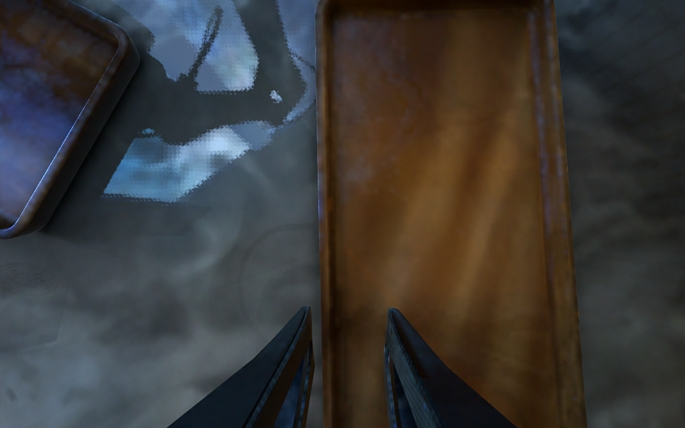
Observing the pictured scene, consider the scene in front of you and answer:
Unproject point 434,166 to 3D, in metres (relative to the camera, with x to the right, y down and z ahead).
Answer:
(0.045, -0.023, 0.116)

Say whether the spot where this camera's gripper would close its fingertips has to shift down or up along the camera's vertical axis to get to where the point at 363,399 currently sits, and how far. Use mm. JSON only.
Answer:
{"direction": "down", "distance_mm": 45}

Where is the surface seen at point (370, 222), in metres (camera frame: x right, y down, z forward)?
(0.014, 0.004, 0.115)

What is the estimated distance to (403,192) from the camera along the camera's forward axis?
11.6cm

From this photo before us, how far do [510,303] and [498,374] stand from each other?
3.4 centimetres

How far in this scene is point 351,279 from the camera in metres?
0.114

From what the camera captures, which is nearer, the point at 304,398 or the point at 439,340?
the point at 304,398

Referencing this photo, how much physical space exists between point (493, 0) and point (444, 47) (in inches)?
1.26

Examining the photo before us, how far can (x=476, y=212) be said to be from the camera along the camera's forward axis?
0.115 metres

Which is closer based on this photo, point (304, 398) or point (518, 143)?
point (304, 398)

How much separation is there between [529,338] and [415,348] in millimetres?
86

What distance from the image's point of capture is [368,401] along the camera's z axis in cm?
11.1

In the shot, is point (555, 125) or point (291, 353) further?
point (555, 125)

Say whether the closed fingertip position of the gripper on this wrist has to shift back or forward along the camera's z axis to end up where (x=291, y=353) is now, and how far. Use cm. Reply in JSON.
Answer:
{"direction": "back", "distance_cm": 3.1}

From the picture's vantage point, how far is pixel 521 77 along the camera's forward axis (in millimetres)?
119

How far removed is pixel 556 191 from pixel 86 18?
24.0 centimetres

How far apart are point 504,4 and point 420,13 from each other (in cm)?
4.2

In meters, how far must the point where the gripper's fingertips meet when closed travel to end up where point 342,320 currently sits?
0.022

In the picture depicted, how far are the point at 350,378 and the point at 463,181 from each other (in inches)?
4.30

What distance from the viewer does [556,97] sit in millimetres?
111

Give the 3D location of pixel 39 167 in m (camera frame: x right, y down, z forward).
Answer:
(-0.151, -0.023, 0.117)

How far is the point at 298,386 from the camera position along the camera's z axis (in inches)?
3.04

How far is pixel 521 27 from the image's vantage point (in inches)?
4.72

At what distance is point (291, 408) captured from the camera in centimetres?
7.3

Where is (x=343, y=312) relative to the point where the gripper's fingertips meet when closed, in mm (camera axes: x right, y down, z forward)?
(-2, 5, 20)
